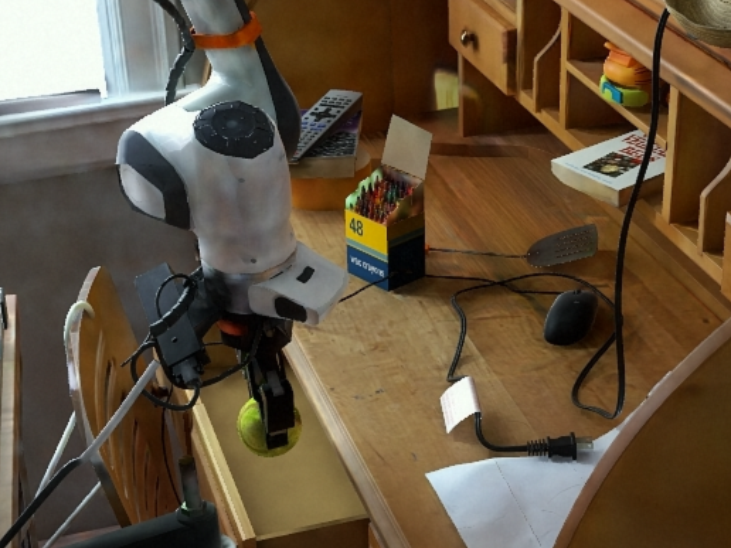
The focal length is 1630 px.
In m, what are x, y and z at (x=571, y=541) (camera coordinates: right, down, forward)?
(0.148, 0.192, 1.162)

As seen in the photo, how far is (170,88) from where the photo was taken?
151.5 cm

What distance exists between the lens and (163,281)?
1496 millimetres

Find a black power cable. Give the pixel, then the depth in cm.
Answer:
(458, 402), 161.9 cm

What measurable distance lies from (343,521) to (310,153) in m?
0.638

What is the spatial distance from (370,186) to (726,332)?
2.687 ft

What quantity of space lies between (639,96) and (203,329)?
0.543m

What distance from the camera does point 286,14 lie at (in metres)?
2.215

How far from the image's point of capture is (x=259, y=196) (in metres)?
1.380

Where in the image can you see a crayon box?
(387, 242)

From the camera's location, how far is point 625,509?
116.3cm

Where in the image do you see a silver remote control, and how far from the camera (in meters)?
(342, 102), 2.159 meters

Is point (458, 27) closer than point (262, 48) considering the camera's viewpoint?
No

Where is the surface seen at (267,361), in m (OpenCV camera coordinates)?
(-0.091, 0.081, 1.499)

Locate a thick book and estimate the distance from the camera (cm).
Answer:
[342, 159], 205.6 cm

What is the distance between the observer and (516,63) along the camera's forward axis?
1998 mm

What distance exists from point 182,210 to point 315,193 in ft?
2.197

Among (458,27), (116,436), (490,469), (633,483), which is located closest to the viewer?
(633,483)

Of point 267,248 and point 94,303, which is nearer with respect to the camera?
point 267,248

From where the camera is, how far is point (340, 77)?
89.61 inches

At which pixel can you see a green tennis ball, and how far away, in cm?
(245, 421), 157.7 cm

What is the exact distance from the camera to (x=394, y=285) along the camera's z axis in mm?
1888
